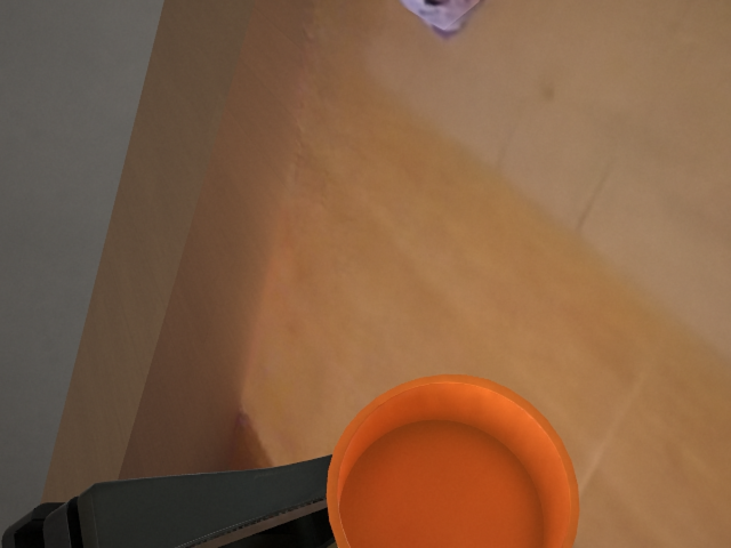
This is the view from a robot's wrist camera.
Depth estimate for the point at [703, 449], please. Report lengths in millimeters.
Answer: The depth is 1251 mm.
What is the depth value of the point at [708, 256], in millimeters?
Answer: 1283 mm or so.
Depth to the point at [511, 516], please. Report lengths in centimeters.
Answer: That's 12.8 cm.
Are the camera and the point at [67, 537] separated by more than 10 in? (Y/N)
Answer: N.
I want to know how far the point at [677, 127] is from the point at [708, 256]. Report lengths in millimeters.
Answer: About 219 mm, straight-line.
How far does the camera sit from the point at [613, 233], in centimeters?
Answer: Roughly 145.5 cm from the viewpoint.
